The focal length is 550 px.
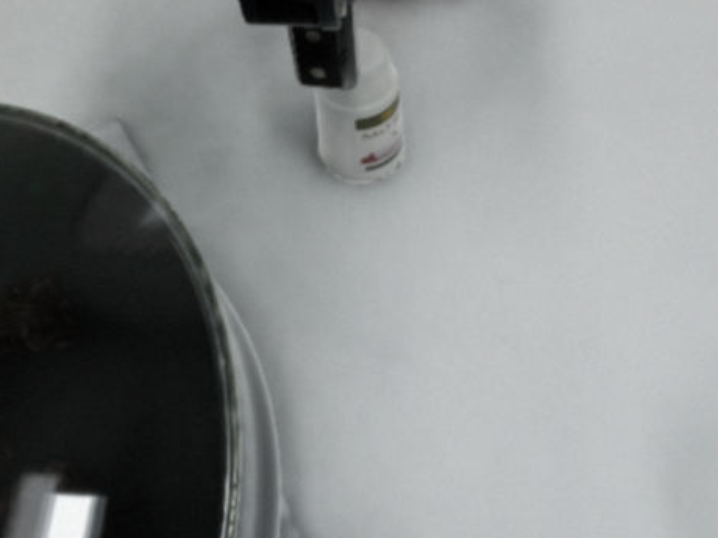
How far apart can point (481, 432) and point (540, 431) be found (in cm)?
2.3

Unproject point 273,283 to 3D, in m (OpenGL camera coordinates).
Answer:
(-0.041, -0.006, -0.262)

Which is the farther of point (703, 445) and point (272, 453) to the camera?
point (703, 445)

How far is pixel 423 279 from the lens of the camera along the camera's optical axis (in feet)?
0.850

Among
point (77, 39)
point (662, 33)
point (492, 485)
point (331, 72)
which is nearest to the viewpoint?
point (331, 72)

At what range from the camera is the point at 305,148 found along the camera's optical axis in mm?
294

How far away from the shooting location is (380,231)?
0.888 feet

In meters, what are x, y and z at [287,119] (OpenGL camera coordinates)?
(-0.040, 0.084, -0.303)

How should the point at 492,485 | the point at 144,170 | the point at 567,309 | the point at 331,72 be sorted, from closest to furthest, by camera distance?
the point at 331,72 < the point at 492,485 < the point at 567,309 < the point at 144,170

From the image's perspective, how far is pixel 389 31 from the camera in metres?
0.327

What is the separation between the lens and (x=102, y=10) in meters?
0.351

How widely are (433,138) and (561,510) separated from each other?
0.588ft

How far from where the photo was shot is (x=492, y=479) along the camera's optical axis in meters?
0.223

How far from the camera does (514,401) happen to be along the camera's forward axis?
0.771 ft

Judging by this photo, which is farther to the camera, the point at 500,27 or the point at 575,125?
the point at 500,27

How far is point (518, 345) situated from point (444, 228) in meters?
0.064

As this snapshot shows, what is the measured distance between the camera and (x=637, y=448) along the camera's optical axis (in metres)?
0.226

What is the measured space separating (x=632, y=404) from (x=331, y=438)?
121mm

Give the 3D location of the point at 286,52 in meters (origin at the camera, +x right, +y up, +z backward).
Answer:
(-0.044, 0.131, -0.325)

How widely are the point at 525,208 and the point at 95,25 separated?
0.295m

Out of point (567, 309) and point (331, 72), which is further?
point (567, 309)

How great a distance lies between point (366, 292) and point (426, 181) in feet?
0.221

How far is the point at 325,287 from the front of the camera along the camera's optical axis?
0.260m
